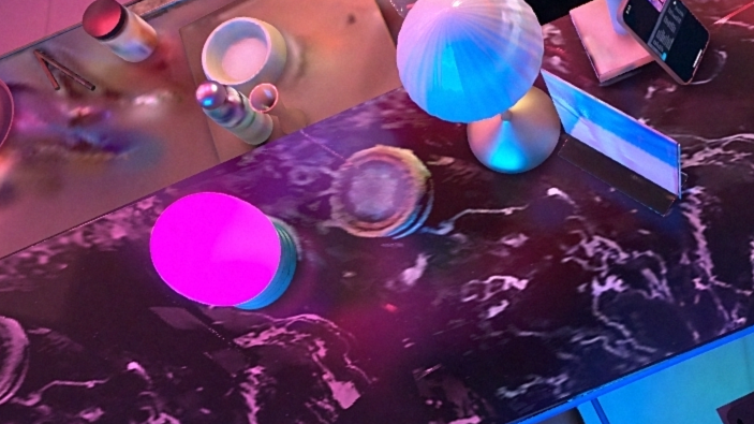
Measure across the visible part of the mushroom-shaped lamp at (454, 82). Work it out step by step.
Physical size ≈ 12.8 cm
Edge pixels: (407, 92), (541, 65)
Size in pixels = √((541 - 407)² + (92 - 65)²) = 137 px
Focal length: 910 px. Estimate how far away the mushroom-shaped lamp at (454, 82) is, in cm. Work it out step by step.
Depth = focal length × physical size / size in pixels = 910 × 12.8 / 137 = 85.0 cm
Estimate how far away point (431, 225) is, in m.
1.056
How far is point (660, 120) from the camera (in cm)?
104.0
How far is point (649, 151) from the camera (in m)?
0.897
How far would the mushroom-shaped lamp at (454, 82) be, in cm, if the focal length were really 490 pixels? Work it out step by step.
Depth = focal length × physical size / size in pixels = 490 × 12.8 / 137 = 45.8 cm
